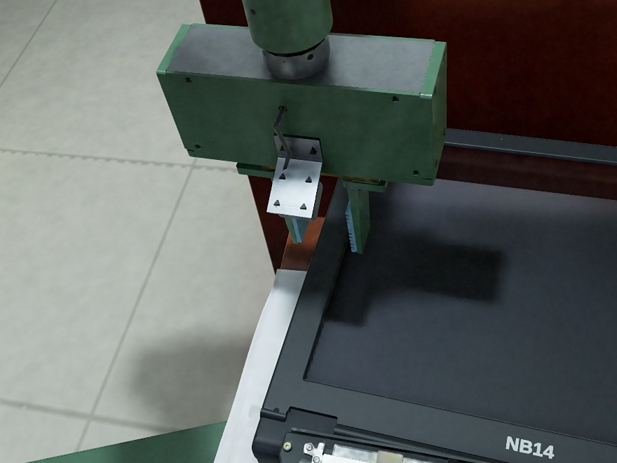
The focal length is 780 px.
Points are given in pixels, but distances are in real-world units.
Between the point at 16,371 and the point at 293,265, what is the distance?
1.033m

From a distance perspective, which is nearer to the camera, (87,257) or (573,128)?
(573,128)

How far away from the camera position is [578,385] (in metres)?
0.488

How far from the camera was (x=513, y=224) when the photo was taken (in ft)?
1.864

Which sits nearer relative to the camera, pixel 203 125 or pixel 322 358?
pixel 203 125

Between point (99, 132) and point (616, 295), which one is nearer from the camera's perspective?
point (616, 295)

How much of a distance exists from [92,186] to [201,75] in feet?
4.510

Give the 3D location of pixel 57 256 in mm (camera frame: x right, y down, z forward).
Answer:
(-523, 52, 1622)

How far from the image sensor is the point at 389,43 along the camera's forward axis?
420 millimetres

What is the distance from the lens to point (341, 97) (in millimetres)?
410

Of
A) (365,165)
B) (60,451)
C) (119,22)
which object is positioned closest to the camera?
(365,165)

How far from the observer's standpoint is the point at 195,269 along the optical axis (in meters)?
1.557

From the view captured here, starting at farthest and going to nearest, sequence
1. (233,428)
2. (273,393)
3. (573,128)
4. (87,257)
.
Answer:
(87,257) → (573,128) → (233,428) → (273,393)

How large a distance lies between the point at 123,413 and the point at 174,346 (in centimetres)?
15.2

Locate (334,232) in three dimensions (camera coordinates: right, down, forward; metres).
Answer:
(0.019, 0.001, 0.575)

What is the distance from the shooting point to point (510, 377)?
496 mm

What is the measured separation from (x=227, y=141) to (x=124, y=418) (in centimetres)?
102.5

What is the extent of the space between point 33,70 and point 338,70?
179.3 cm

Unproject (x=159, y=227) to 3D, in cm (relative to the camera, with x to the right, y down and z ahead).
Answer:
(-31.2, -0.8, 163.6)

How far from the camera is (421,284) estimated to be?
54.7 cm

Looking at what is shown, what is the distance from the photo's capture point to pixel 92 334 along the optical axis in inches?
58.77

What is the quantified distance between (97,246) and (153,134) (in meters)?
0.327

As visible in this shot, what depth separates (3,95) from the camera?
1970 millimetres
